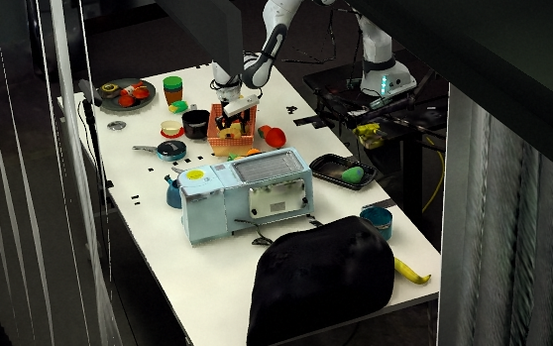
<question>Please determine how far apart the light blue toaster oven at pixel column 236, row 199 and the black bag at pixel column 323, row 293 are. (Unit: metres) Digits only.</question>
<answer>0.59</answer>
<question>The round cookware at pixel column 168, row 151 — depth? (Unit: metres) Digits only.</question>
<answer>5.08</answer>
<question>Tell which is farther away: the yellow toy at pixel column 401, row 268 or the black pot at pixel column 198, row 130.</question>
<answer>black pot</answer>
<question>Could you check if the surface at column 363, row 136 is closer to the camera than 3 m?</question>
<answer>no</answer>
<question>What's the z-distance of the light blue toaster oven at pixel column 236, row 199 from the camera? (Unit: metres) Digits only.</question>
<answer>4.56</answer>
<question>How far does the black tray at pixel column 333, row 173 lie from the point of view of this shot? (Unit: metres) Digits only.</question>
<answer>4.97</answer>
